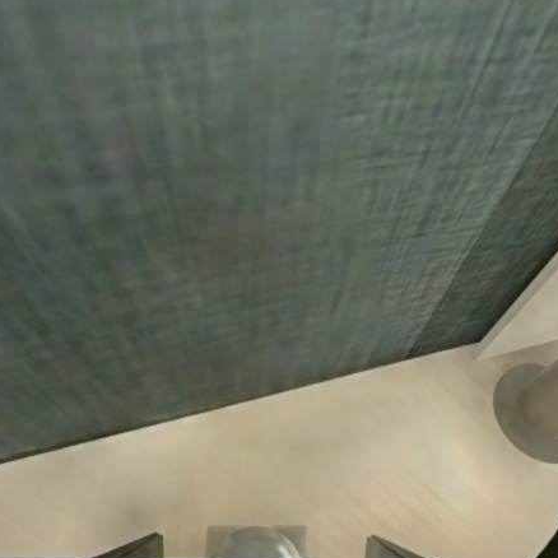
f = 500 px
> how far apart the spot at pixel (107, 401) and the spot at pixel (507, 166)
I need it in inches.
I get 6.0 inches.
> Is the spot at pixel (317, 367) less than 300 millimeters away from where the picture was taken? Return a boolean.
true
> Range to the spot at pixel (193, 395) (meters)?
I'd estimate 0.202 meters.
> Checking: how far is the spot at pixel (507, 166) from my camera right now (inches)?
Its depth is about 4.6 inches.
